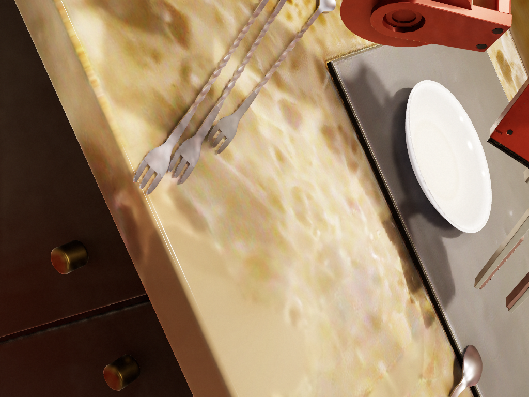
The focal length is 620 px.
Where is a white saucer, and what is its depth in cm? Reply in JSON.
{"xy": [460, 178], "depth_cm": 65.3}
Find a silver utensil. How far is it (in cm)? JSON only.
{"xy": [191, 148], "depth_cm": 39.7}
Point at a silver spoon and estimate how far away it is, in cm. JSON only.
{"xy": [472, 372], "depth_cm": 55.2}
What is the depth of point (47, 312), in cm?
55.2
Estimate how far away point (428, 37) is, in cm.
30.9
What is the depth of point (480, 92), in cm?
78.1
